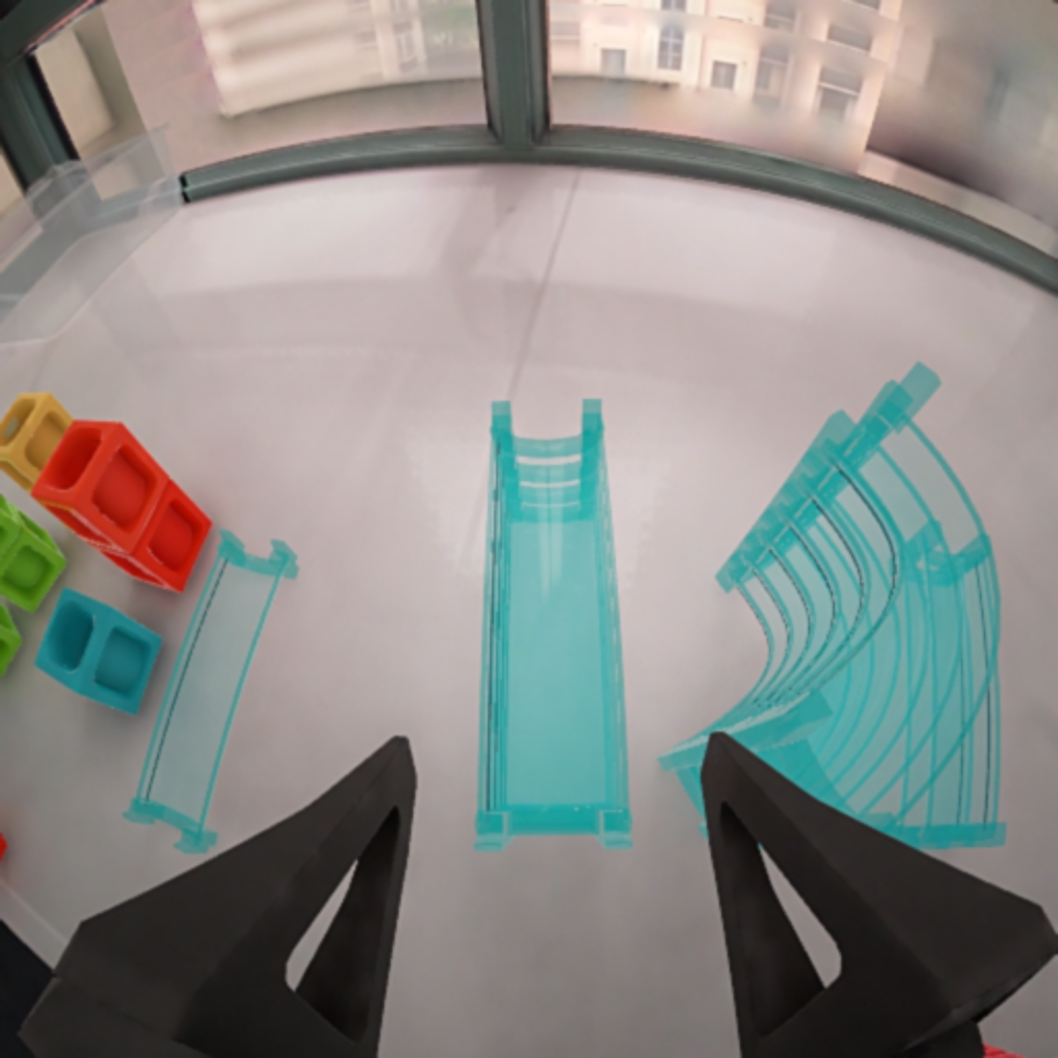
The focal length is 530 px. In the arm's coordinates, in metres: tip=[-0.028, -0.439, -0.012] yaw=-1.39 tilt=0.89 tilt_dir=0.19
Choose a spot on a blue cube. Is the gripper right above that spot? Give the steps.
Blue cube: pixel (81, 629)
Going straight down, the gripper lands at: (557, 773)
Error right in the image ≈ -0.235 m
Error up in the image ≈ 0.043 m
Image right, in the arm's axes = (cos(yaw), sin(yaw)) = (cos(-1.39), sin(-1.39)) = (0.180, -0.984)
Image up, in the arm's axes = (-sin(yaw), cos(yaw)) = (0.984, 0.180)
Move = error right × image right + error up × image up = -0.235 × (0.180, -0.984) + 0.043 × (0.984, 0.180) = (0.000, 0.239) m
Goal = tip + move = (-0.028, -0.439) + (0.000, 0.239) = (-0.028, -0.200) m
Distance to move = √(0.000² + 0.239²) = 0.239 m
Lined up (within 0.02 m)? 0.239 ≥ 0.02, so no
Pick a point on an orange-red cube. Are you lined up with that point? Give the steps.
Orange-red cube: pixel (180, 521)
Going straight down, the gripper lands at: (557, 773)
Error right in the image ≈ -0.191 m
Error up in the image ≈ 0.109 m
Image right, in the arm's axes = (cos(yaw), sin(yaw)) = (cos(-1.39), sin(-1.39)) = (0.180, -0.984)
Image up, in the arm's axes = (-sin(yaw), cos(yaw)) = (0.984, 0.180)
Move = error right × image right + error up × image up = -0.191 × (0.180, -0.984) + 0.109 × (0.984, 0.180) = (0.073, 0.208) m
Goal = tip + move = (-0.028, -0.439) + (0.073, 0.208) = (0.045, -0.231) m
Distance to move = √(0.073² + 0.208²) = 0.220 m
Lined up (within 0.02 m)? 0.220 ≥ 0.02, so no
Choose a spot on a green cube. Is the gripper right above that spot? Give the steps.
Green cube: pixel (27, 583)
Going straight down, the gripper lands at: (557, 773)
Error right in the image ≈ -0.323 m
Error up in the image ≈ 0.071 m
Image right, in the arm's axes = (cos(yaw), sin(yaw)) = (cos(-1.39), sin(-1.39)) = (0.180, -0.984)
Image up, in the arm's axes = (-sin(yaw), cos(yaw)) = (0.984, 0.180)
Move = error right × image right + error up × image up = -0.323 × (0.180, -0.984) + 0.071 × (0.984, 0.180) = (0.012, 0.331) m
Goal = tip + move = (-0.028, -0.439) + (0.012, 0.331) = (-0.016, -0.108) m
Distance to move = √(0.012² + 0.331²) = 0.331 m
Lined up (within 0.02 m)? 0.331 ≥ 0.02, so no
